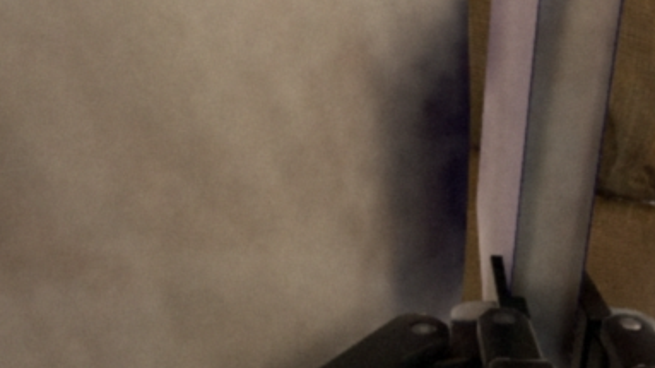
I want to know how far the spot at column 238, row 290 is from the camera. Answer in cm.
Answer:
roughly 10 centimetres
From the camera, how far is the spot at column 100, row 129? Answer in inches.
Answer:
roughly 3 inches
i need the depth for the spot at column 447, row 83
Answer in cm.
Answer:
roughly 19 centimetres
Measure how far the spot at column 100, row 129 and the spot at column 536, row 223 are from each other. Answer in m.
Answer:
roughly 0.09 metres
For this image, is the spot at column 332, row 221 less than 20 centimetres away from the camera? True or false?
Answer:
true
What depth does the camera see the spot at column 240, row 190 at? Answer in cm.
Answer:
roughly 10 centimetres
